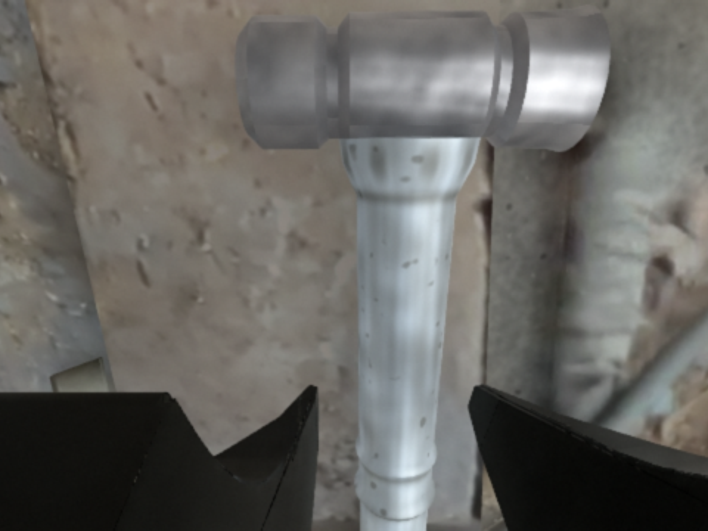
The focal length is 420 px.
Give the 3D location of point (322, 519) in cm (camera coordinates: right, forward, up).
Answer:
(-1.5, 19.0, -11.5)

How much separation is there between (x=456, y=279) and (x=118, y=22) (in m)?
0.145

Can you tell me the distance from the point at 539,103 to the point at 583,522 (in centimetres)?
9.5

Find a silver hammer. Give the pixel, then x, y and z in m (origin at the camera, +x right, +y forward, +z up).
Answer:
(304, 89), at (-0.013, 0.108, 0.045)

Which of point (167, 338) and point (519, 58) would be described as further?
point (167, 338)

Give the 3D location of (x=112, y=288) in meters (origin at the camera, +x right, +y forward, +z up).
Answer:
(-0.093, 0.158, -0.009)

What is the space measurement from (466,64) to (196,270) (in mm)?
114

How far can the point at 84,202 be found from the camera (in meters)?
0.149

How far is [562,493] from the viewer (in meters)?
0.085

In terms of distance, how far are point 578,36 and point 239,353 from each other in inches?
5.89

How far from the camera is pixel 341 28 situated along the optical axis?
11.1cm

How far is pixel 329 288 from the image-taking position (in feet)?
0.527

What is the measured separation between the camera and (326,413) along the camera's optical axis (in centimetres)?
17.6

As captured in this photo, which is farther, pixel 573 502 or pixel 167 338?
pixel 167 338

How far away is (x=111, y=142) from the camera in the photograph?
14.4 cm

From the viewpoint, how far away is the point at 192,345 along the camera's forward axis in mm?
166

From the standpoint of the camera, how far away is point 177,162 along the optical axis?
14.6 centimetres

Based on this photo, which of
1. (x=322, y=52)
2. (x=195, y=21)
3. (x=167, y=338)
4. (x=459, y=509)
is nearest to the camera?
(x=322, y=52)
